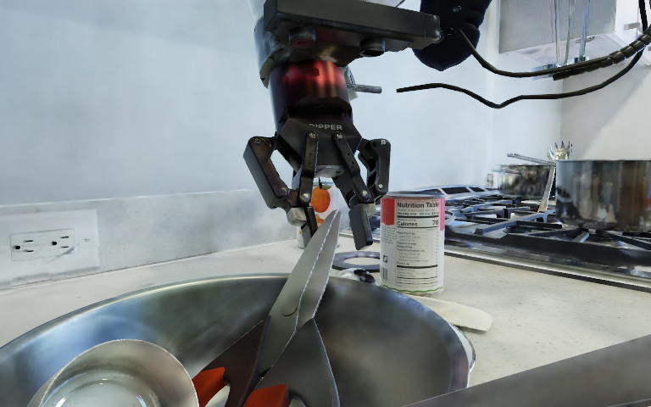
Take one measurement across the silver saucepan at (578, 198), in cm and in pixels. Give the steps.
Actual span ≈ 10.2 cm
Endpoints: (577, 227), (580, 159)
Span in the image = sqrt((580 - 577)^2 + (227 - 159)^2) = 68 px
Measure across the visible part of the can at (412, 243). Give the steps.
Actual span ≈ 7.1 cm
Endpoints: (380, 243), (444, 244)
Span in the image = sqrt((444 - 380)^2 + (244 - 243)^2) = 64 px
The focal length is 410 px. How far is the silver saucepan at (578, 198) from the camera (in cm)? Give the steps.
Depth = focal length * actual span / span in the image = 410 * 10.2 / 68 = 61.5 cm
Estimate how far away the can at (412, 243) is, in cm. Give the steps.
Depth = focal length * actual span / span in the image = 410 * 7.1 / 64 = 45.5 cm
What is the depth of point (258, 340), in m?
0.22
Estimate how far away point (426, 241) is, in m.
0.45
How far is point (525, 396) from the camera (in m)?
0.09
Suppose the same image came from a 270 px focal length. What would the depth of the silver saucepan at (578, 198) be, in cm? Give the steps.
Depth = focal length * actual span / span in the image = 270 * 10.2 / 68 = 40.5 cm
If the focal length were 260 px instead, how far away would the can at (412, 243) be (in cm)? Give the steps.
Depth = focal length * actual span / span in the image = 260 * 7.1 / 64 = 28.8 cm
